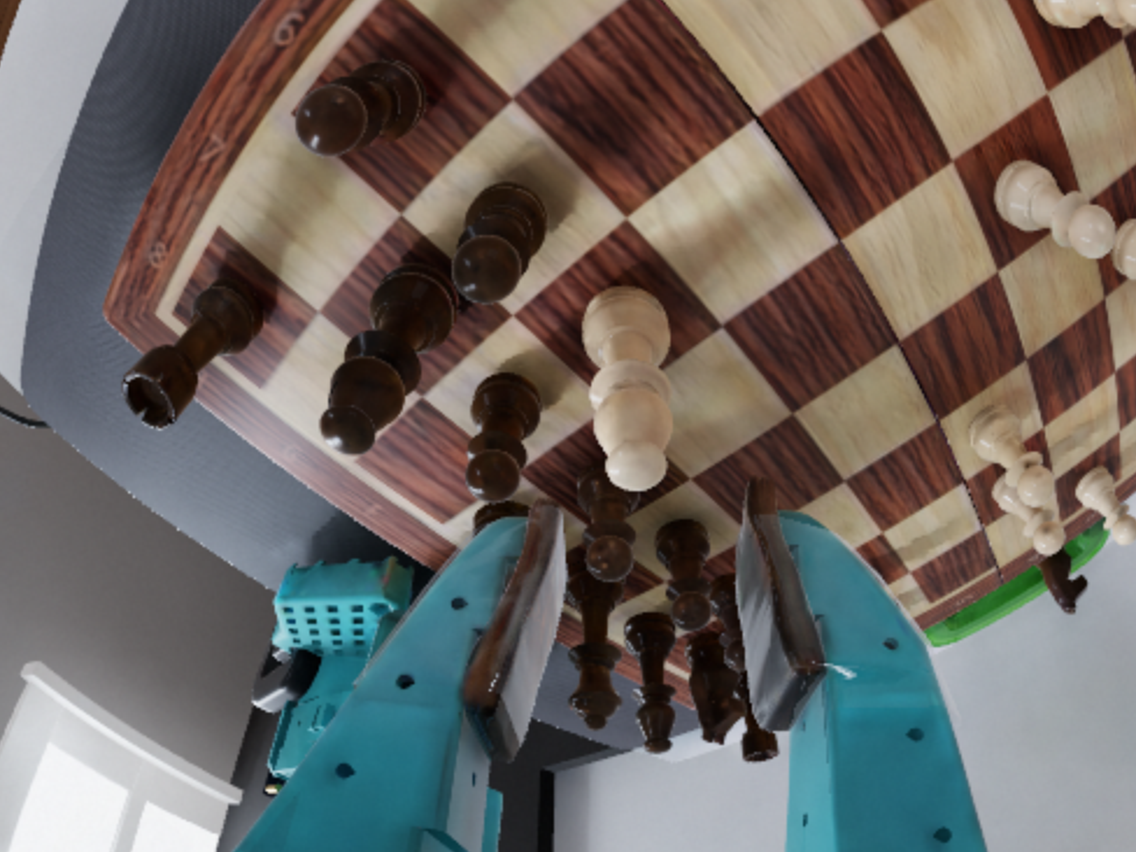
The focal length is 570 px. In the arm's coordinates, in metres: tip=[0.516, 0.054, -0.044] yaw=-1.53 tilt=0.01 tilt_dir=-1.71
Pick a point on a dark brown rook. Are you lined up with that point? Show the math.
Dark brown rook: pixel (215, 317)
Going straight down, the gripper lands at: (671, 425)
Gap right in the picture ~ -0.090 m
Gap up in the picture ~ 0.012 m
Picture right, in the arm's axes = (cos(yaw), sin(yaw)) = (cos(-1.53), sin(-1.53)) = (0.041, -0.999)
Picture up, in the arm's axes = (-sin(yaw), cos(yaw)) = (0.999, 0.041)
Move = gap right * picture right + gap up * picture up = -0.090 * (0.041, -0.999) + 0.012 * (0.999, 0.041) = (0.008, 0.090) m
Target = tip + move = (0.516, 0.054) + (0.008, 0.090) = (0.524, 0.144) m
Length of the move = sqrt(0.008**2 + 0.090**2) = 0.090 m
Lined up (within 0.02 m)? 0.090 >= 0.02, so no
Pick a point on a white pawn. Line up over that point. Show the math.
White pawn: pixel (1092, 485)
Going straight down, the gripper lands at: (671, 425)
Gap right in the picture ~ 0.155 m
Gap up in the picture ~ -0.053 m
Picture right, in the arm's axes = (cos(yaw), sin(yaw)) = (cos(-1.53), sin(-1.53)) = (0.041, -0.999)
Picture up, in the arm's axes = (-sin(yaw), cos(yaw)) = (0.999, 0.041)
Move = gap right * picture right + gap up * picture up = 0.155 * (0.041, -0.999) + (-0.053) * (0.999, 0.041) = (-0.047, -0.157) m
Target = tip + move = (0.516, 0.054) + (-0.047, -0.157) = (0.469, -0.103) m
Length of the move = sqrt((-0.047)**2 + (-0.157)**2) = 0.164 m
Lined up before the move (within 0.02 m)? 0.164 >= 0.02, so no
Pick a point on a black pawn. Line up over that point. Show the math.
Black pawn: pixel (480, 278)
Going straight down, the gripper lands at: (671, 425)
Gap right in the picture ~ -0.027 m
Gap up in the picture ~ 0.023 m
Picture right, in the arm's axes = (cos(yaw), sin(yaw)) = (cos(-1.53), sin(-1.53)) = (0.041, -0.999)
Picture up, in the arm's axes = (-sin(yaw), cos(yaw)) = (0.999, 0.041)
Move = gap right * picture right + gap up * picture up = -0.027 * (0.041, -0.999) + 0.023 * (0.999, 0.041) = (0.022, 0.028) m
Target = tip + move = (0.516, 0.054) + (0.022, 0.028) = (0.538, 0.082) m
Length of the move = sqrt(0.022**2 + 0.028**2) = 0.036 m
Lined up before the move (within 0.02 m)? 0.036 >= 0.02, so no
